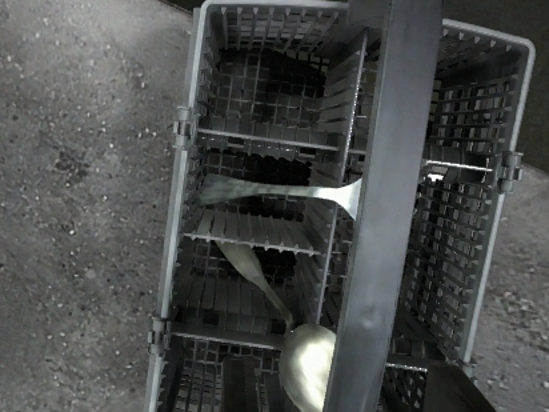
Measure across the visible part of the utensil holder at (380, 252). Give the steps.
True size ≈ 15.2 cm
Edges: (163, 240), (487, 280)
Size in pixels = √((487 − 163)² + (280 − 240)²) = 326 px
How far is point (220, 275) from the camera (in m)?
0.434
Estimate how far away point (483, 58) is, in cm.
32.6
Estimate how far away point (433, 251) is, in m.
0.375
